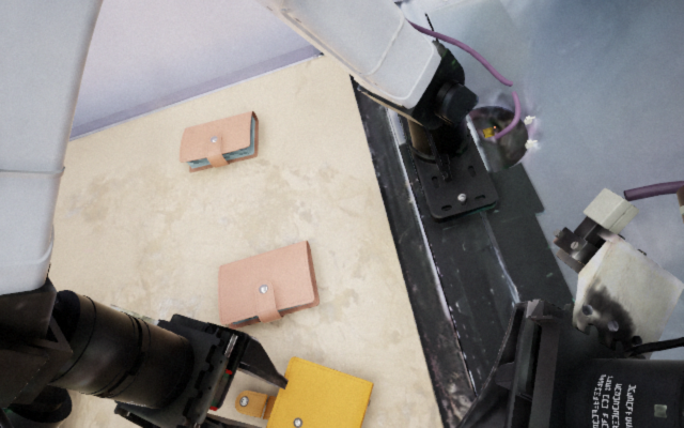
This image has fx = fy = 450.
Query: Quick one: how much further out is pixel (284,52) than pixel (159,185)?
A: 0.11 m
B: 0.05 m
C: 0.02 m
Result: A
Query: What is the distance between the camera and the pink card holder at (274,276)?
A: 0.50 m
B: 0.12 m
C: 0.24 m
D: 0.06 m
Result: A
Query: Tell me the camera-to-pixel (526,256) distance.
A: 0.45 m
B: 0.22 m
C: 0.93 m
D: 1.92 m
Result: A
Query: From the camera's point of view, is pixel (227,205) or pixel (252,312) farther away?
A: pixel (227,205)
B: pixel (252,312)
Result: A
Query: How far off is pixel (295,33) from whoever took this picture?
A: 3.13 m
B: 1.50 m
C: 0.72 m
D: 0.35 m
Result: C
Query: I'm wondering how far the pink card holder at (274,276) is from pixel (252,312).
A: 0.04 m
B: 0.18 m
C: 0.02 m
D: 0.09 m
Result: A
